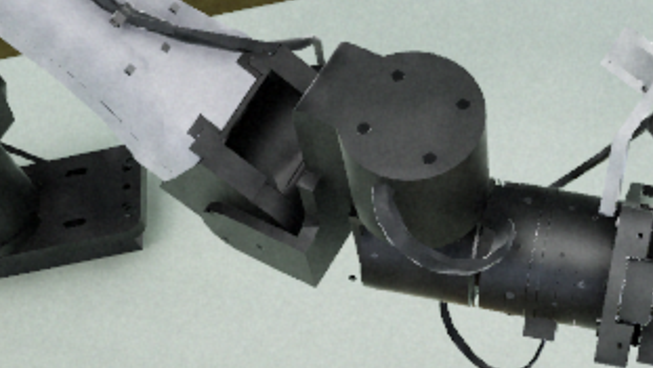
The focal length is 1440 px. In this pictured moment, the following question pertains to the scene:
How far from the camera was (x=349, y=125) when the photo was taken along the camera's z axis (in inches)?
21.38

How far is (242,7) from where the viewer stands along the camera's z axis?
2.116 meters

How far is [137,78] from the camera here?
60.5 centimetres

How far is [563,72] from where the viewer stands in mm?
949

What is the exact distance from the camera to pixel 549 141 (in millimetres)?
923

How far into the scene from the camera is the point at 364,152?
53.7 centimetres

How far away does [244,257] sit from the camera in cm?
94.0

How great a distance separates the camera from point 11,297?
97.4 cm

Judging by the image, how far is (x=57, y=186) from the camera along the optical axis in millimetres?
979
